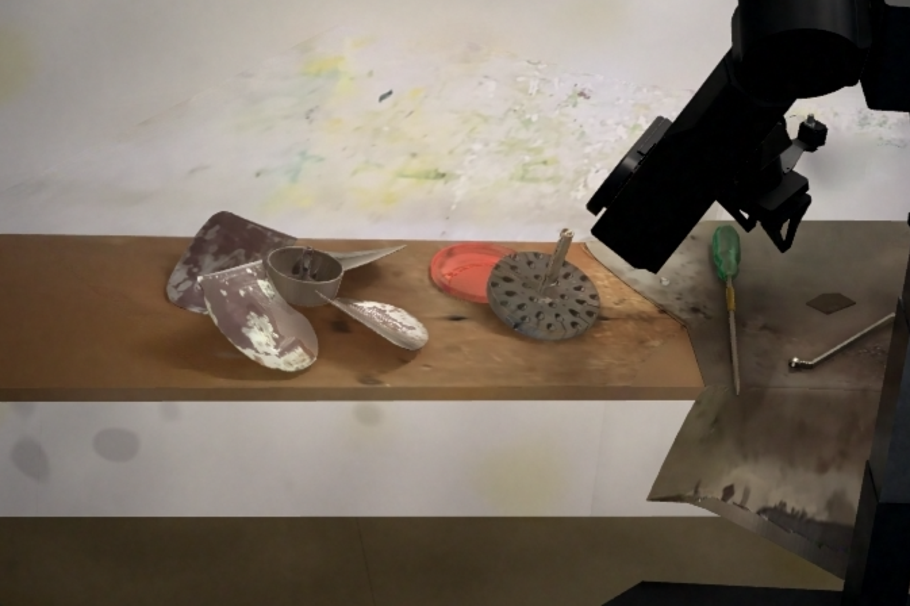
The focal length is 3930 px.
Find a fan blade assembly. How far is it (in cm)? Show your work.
Pixel: (265, 269)
Endpoints: (172, 275), (421, 322)
Apparent size = sqrt((421 - 172)^2 + (322 - 275)^2) = 253 px
Real size ≈ 29.2 cm
Depth = focal length * real size / apparent size = 3930 * 29.2 / 253 = 453.6 cm
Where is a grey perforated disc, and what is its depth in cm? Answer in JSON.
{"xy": [563, 296], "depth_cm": 454.4}
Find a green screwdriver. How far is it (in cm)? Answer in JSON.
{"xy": [729, 264], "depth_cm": 464.2}
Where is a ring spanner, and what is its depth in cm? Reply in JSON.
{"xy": [834, 352], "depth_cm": 452.5}
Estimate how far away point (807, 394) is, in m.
4.466
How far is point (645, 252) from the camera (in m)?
4.162
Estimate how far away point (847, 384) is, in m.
4.481
